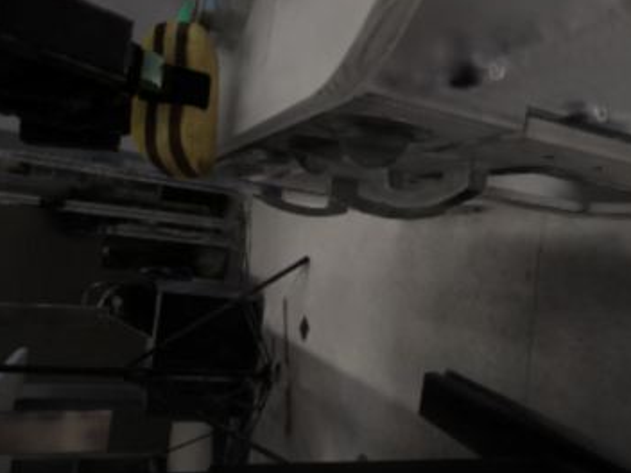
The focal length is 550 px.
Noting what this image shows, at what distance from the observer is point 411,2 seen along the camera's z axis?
0.154 metres

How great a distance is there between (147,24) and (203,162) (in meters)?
0.397

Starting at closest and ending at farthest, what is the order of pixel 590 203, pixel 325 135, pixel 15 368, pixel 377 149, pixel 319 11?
pixel 319 11
pixel 377 149
pixel 325 135
pixel 590 203
pixel 15 368

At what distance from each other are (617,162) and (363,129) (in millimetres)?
117

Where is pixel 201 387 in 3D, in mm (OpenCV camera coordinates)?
(-368, 492, 1800)

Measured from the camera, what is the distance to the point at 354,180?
1.652 feet

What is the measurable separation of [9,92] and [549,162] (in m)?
0.274

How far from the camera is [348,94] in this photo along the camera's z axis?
18.9 cm

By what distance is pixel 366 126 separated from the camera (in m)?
0.241

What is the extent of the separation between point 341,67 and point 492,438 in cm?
62.2

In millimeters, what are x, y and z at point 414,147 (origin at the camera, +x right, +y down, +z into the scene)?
(54, -48, 296)

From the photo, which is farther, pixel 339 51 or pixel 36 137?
pixel 36 137

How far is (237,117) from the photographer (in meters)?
0.314

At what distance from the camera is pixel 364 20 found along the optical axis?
157 mm

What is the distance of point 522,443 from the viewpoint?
624 mm

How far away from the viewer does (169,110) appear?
302 millimetres

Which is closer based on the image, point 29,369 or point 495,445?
point 495,445
